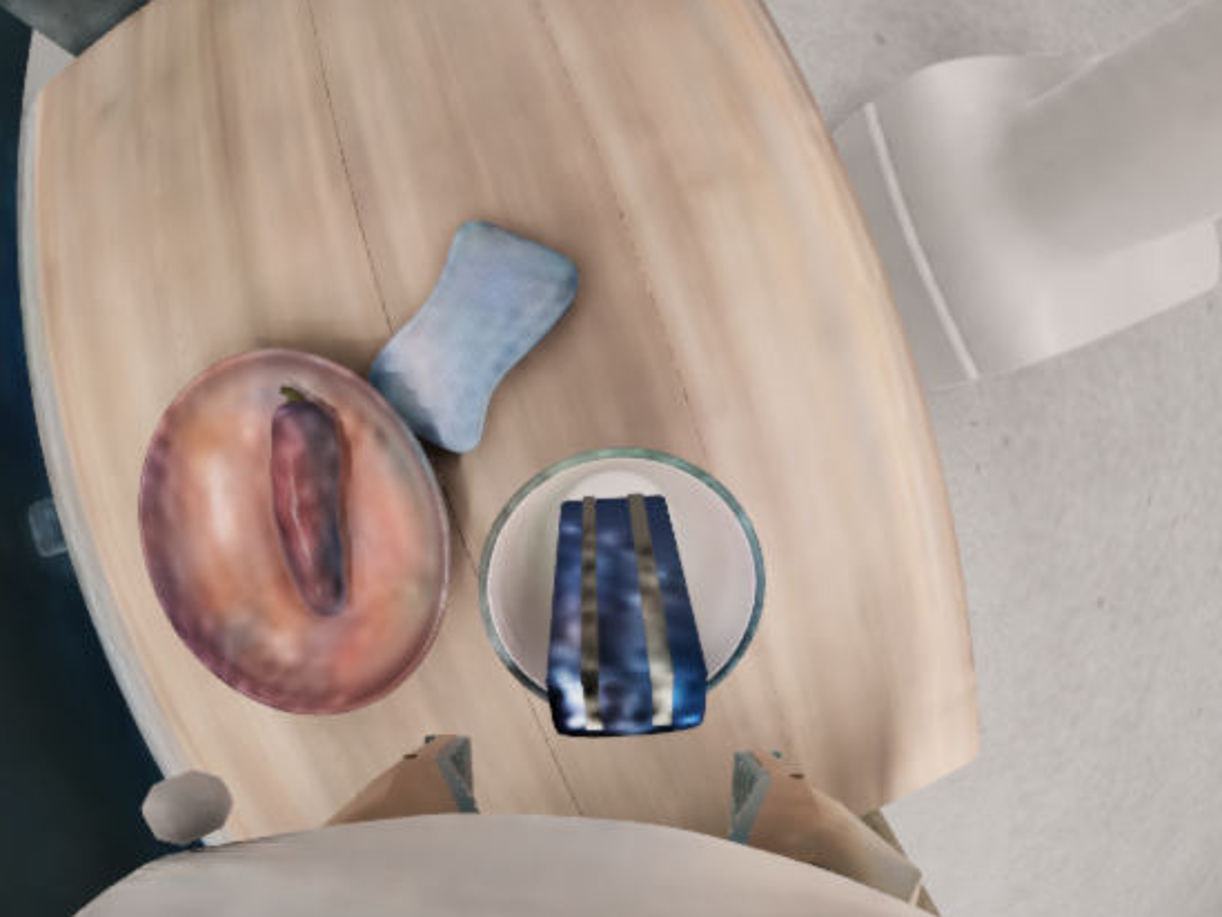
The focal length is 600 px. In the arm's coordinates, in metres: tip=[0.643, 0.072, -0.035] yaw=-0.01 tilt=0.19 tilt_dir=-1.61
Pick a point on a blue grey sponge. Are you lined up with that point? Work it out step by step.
Blue grey sponge: pixel (472, 294)
Where the gripper would land: (599, 715)
Offset right in the image ≈ -0.069 m
Offset up in the image ≈ 0.169 m
Image right, in the arm's axes = (cos(yaw), sin(yaw)) = (cos(-0.01), sin(-0.01)) = (1.000, -0.010)
Image up, in the arm's axes = (-sin(yaw), cos(yaw)) = (0.010, 1.000)
Move = offset right · image right + offset up · image up = -0.069 · (1.000, -0.010) + 0.169 · (0.010, 1.000) = (-0.067, 0.170) m
Target = tip + move = (0.643, 0.072) + (-0.067, 0.170) = (0.576, 0.242) m
Distance to move = √((-0.067)² + 0.170²) = 0.183 m
Lined up (within 0.02 m)? 0.183 ≥ 0.02, so no
